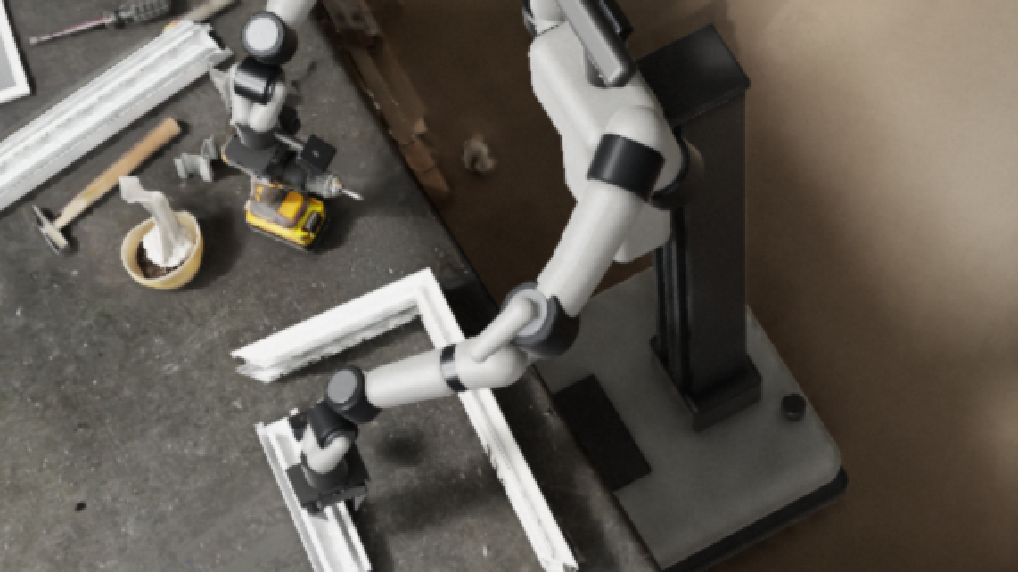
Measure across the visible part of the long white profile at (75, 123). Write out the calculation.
True size: about 8.6 cm
Endpoints: (60, 101), (92, 148)
Apparent size = sqrt((92 - 60)^2 + (148 - 101)^2) = 57 px
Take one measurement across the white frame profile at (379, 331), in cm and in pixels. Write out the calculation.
True size: about 28.1 cm
Endpoints: (265, 381), (447, 303)
Apparent size = sqrt((447 - 265)^2 + (381 - 303)^2) = 198 px
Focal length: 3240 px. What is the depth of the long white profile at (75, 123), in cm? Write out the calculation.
Depth = focal length * true size / apparent size = 3240 * 8.6 / 57 = 488.8 cm
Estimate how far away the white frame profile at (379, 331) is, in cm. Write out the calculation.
Depth = focal length * true size / apparent size = 3240 * 28.1 / 198 = 459.8 cm
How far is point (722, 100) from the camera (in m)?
4.357
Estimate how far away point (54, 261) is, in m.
4.695
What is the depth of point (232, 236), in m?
4.687
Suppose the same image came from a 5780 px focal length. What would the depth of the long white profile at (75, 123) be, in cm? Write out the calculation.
Depth = focal length * true size / apparent size = 5780 * 8.6 / 57 = 872.1 cm
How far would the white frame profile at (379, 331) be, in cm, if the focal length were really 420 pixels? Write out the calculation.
Depth = focal length * true size / apparent size = 420 * 28.1 / 198 = 59.6 cm
